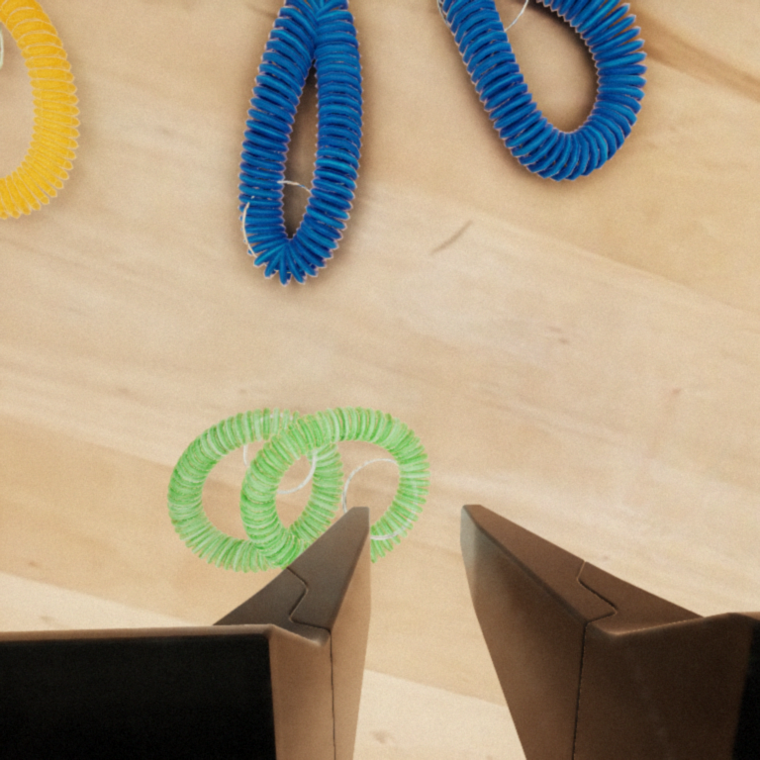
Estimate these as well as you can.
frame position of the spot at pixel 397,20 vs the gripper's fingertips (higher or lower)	higher
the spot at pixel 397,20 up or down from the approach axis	up
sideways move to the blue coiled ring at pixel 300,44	left 0.025 m
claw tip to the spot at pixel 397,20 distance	0.119 m
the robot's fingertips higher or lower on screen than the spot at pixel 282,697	higher
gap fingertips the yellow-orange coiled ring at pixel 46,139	0.121 m
